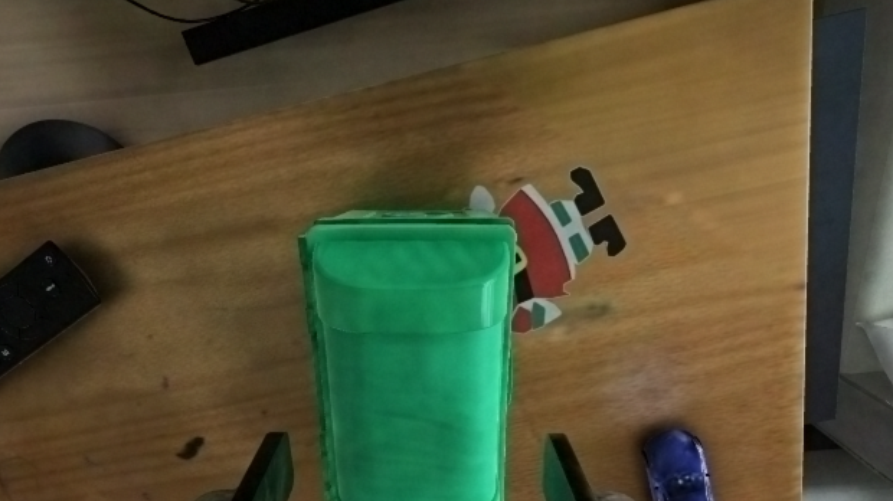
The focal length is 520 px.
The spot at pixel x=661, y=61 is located eight inches from the end effector's fingertips.
